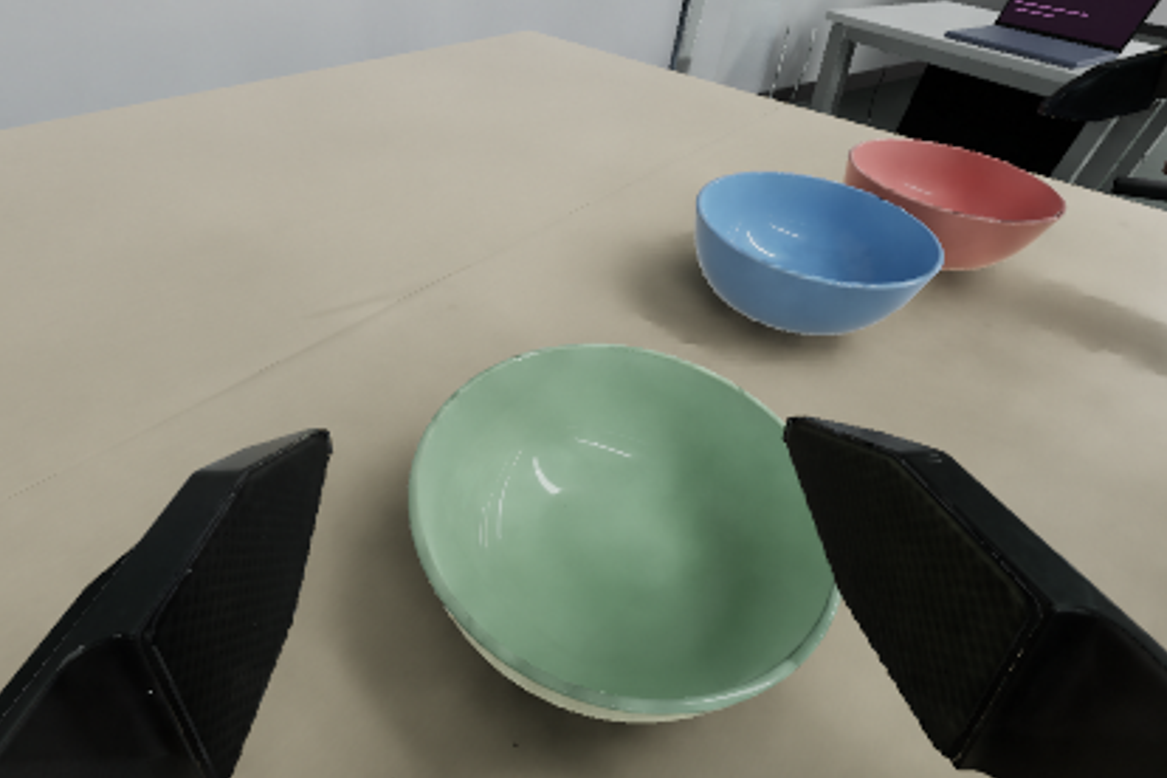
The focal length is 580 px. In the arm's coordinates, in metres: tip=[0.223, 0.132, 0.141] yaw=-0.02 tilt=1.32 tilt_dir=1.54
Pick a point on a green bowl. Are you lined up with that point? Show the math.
Green bowl: pixel (635, 500)
Where the gripper would land, going straight down: (532, 666)
Gap right in the picture ~ 0.045 m
Gap up in the picture ~ 0.069 m
Picture right, in the arm's axes = (cos(yaw), sin(yaw)) = (cos(-0.02), sin(-0.02)) = (1.000, -0.020)
Picture up, in the arm's axes = (-sin(yaw), cos(yaw)) = (0.020, 1.000)
Move = gap right * picture right + gap up * picture up = 0.045 * (1.000, -0.020) + 0.069 * (0.020, 1.000) = (0.046, 0.068) m
Target = tip + move = (0.223, 0.132) + (0.046, 0.068) = (0.269, 0.200) m
Length of the move = sqrt(0.046**2 + 0.068**2) = 0.082 m
Lined up (within 0.02 m)? 0.082 >= 0.02, so no
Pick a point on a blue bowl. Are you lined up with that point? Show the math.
Blue bowl: pixel (852, 266)
Where the gripper would land, going straight down: (532, 666)
Gap right in the picture ~ 0.209 m
Gap up in the picture ~ 0.243 m
Picture right, in the arm's axes = (cos(yaw), sin(yaw)) = (cos(-0.02), sin(-0.02)) = (1.000, -0.020)
Picture up, in the arm's axes = (-sin(yaw), cos(yaw)) = (0.020, 1.000)
Move = gap right * picture right + gap up * picture up = 0.209 * (1.000, -0.020) + 0.243 * (0.020, 1.000) = (0.214, 0.239) m
Target = tip + move = (0.223, 0.132) + (0.214, 0.239) = (0.437, 0.371) m
Length of the move = sqrt(0.214**2 + 0.239**2) = 0.321 m
Lined up (within 0.02 m)? 0.321 >= 0.02, so no
